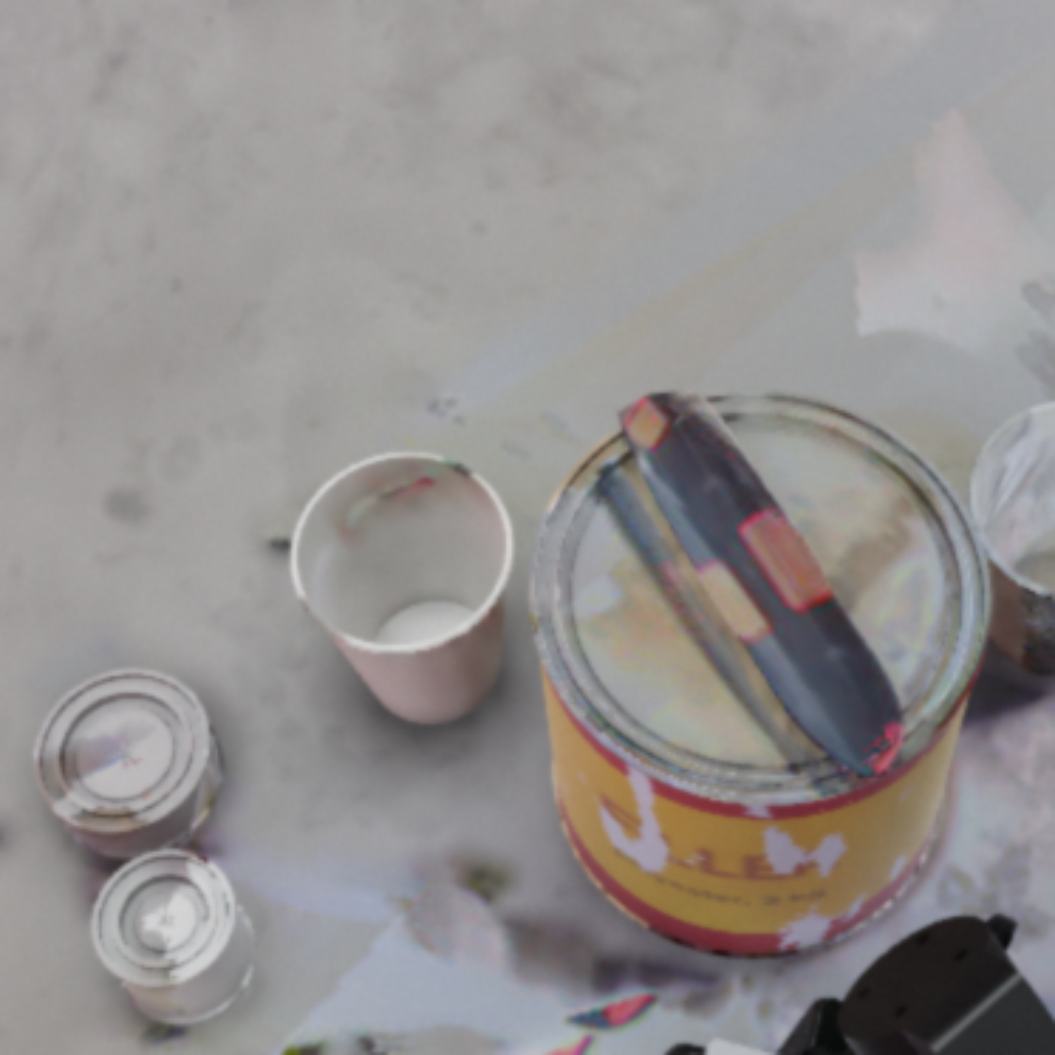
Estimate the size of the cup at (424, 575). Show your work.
Physical size ≈ 8.6 cm
Edges: (339, 646), (506, 508)
Size in the image = sqrt((506 - 339)^2 + (646 - 508)^2) = 217 px
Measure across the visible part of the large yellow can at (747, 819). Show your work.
Physical size ≈ 15.6 cm
Edges: (557, 803), (936, 836)
Size in the image = sqrt((936 - 557)^2 + (836 - 803)^2) = 380 px
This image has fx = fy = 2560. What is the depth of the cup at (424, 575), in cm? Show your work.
Distance from the camera = focal length * physical size / size in the image = 2560 * 8.6 / 217 = 101.5 cm
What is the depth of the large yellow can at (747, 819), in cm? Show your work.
Distance from the camera = focal length * physical size / size in the image = 2560 * 15.6 / 380 = 105.1 cm
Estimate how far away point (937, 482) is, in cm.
96.6
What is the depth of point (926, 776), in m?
0.96
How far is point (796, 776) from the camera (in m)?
0.91
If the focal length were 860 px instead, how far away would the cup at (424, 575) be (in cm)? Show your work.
Distance from the camera = focal length * physical size / size in the image = 860 * 8.6 / 217 = 34.1 cm
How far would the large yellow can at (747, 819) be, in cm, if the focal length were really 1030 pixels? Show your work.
Distance from the camera = focal length * physical size / size in the image = 1030 * 15.6 / 380 = 42.3 cm
